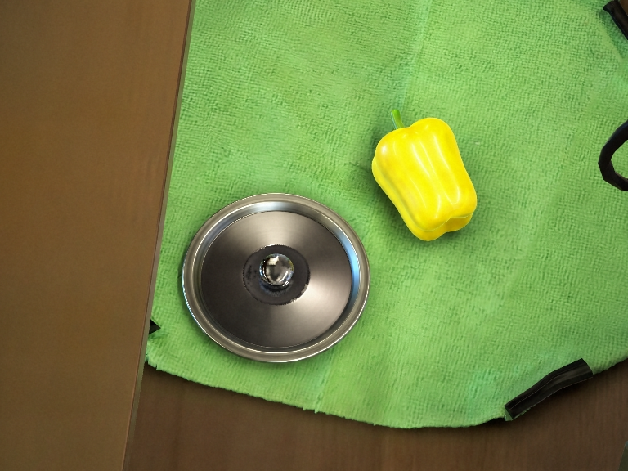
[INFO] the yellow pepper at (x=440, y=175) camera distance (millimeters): 849
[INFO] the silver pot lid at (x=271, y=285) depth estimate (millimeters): 857
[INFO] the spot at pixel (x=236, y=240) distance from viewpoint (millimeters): 871
